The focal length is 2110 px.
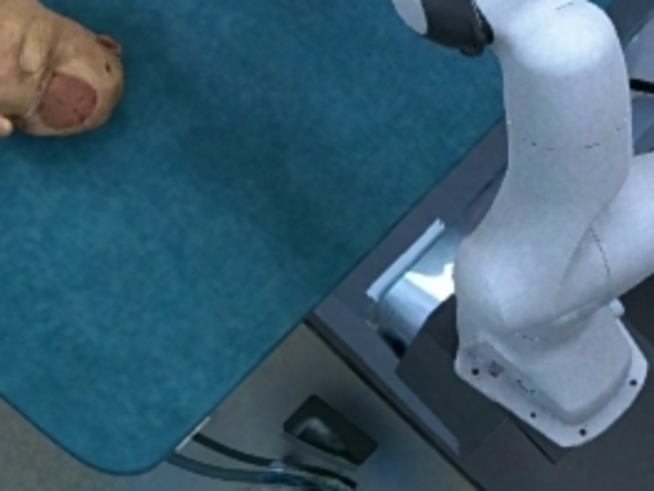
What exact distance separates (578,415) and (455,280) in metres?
0.351

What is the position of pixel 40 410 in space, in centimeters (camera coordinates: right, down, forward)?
(-29.9, 17.3, 224.5)

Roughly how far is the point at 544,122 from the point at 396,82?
0.596m

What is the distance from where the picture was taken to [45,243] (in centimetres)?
228.9

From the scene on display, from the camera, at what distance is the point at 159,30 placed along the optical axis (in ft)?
7.734

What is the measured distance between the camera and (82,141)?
2.319 metres

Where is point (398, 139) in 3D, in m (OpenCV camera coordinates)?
(0.080, -0.118, 2.350)

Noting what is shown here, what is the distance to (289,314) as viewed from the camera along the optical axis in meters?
2.292

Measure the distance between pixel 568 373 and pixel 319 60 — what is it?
1.508 feet

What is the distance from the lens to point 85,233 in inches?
90.35

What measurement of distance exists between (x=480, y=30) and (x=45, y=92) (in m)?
0.638

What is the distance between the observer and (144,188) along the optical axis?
2312 mm

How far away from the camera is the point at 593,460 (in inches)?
112.05

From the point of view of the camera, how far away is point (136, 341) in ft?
7.451

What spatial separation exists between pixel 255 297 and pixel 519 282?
454 millimetres

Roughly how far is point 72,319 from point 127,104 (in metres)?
0.247

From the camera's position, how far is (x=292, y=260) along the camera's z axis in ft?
7.567

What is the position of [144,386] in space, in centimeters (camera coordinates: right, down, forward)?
(-19.3, 14.9, 226.0)
